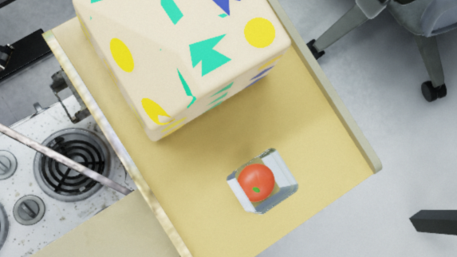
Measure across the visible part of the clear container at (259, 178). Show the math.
Actual size ≈ 6.0 cm
Endpoints: (248, 161), (276, 205)
Size in the image = √((276 - 248)² + (205 - 161)²) = 52 px
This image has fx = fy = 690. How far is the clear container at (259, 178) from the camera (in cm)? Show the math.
Depth = focal length · actual size / size in the image = 690 · 6.0 / 52 = 79.6 cm
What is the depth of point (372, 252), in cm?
194.2
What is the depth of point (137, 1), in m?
0.76
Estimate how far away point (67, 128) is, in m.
1.27
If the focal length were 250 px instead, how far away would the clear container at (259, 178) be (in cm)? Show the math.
Depth = focal length · actual size / size in the image = 250 · 6.0 / 52 = 28.8 cm
